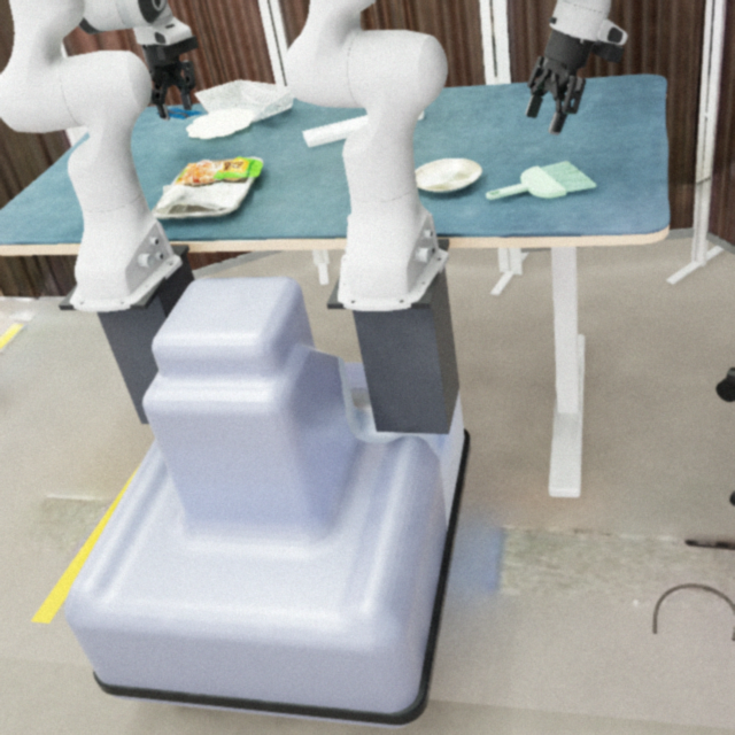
Of the white scalloped mat near <232, 122> and the white printed package near <210, 195>, which has the smaller depth?
=> the white printed package
What depth does the camera see the white wire mesh stand near <257, 89> at? Roughly is fine.
=> 2.2 m
I'm checking: the light green hand brush near <558, 182> further than 2 m from the camera?
=> no
What is the distance between the camera and the spot at pixel <146, 693>? Roughly is fine.
=> 1.6 m
What's the 3D distance the white scalloped mat near <232, 122> to the light green hand brush near <558, 182>? Roughly is fine.
=> 0.9 m
How far from the spot at pixel <395, 16> is the white wire mesh stand near <257, 89>? Roughly is fine.
=> 0.5 m
